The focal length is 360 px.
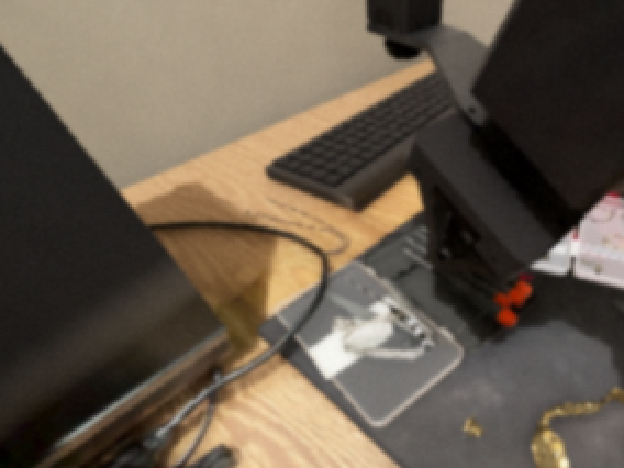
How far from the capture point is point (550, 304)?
22.2cm

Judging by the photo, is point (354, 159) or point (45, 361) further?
point (354, 159)

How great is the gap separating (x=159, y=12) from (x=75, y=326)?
40.6 centimetres

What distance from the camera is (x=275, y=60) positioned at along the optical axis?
1.915 feet

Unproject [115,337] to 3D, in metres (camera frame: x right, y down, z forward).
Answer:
(-0.087, 0.055, 0.198)

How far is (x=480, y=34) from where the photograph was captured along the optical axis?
0.67m

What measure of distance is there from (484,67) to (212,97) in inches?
18.79

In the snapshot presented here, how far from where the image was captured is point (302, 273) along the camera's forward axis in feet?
1.03

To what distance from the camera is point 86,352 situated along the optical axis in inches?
7.57

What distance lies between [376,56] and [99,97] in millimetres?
421

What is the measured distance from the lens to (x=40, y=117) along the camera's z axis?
0.546ft

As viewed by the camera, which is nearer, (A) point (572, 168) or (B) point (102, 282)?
(A) point (572, 168)

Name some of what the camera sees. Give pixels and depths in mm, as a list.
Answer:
- silver wristwatch [379, 326]: 232 mm
- orange capped screwdriver [482, 302]: 225 mm

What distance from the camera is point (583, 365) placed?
0.18m

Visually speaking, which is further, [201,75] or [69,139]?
[201,75]

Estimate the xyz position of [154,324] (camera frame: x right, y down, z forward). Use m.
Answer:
(-0.073, 0.051, 0.207)

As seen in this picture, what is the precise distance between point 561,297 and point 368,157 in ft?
0.84

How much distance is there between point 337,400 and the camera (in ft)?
0.68
